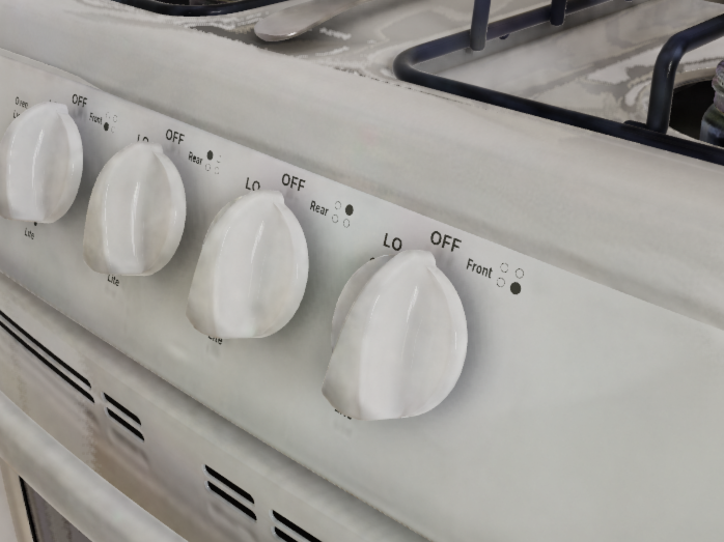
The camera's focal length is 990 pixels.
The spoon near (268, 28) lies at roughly 15.5 inches from the camera.
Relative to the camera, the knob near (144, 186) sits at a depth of 15.2 inches.
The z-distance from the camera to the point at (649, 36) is 18.8 inches.
